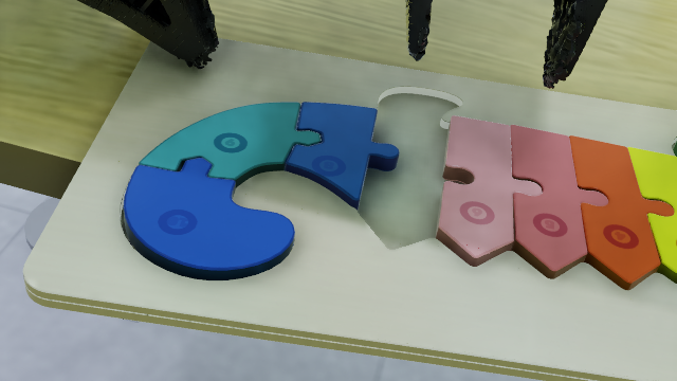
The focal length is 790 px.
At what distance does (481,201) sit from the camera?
236 millimetres

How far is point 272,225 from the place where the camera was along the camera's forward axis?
0.22 metres

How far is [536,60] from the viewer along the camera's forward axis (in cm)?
33.0

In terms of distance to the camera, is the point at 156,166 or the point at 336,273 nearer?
the point at 336,273

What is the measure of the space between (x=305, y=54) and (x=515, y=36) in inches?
4.05

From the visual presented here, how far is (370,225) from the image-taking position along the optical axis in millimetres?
231

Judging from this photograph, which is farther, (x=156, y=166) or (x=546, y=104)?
(x=546, y=104)

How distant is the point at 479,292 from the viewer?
0.693ft

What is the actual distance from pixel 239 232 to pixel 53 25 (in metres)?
0.14

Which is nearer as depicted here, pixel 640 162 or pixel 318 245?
pixel 318 245

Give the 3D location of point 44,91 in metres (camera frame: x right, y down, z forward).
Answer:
(-0.100, -0.034, 0.269)

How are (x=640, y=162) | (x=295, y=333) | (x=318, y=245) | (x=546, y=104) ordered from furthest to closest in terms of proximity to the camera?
(x=546, y=104) > (x=640, y=162) > (x=318, y=245) > (x=295, y=333)

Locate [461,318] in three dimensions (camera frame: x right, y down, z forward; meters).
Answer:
(0.032, 0.033, 0.203)

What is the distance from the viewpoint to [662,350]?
20.3cm

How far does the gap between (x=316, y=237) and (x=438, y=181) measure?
5.2 centimetres

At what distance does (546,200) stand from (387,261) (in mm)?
58

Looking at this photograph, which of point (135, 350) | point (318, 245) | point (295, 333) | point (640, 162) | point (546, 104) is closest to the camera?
point (295, 333)

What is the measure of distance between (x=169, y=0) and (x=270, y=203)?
3.33 inches

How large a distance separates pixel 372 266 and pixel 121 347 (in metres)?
0.96

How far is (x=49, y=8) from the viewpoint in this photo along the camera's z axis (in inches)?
12.33

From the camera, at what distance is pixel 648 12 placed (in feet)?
1.25

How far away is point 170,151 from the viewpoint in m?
0.24

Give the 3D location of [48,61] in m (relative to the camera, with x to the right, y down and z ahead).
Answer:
(-0.105, -0.046, 0.284)
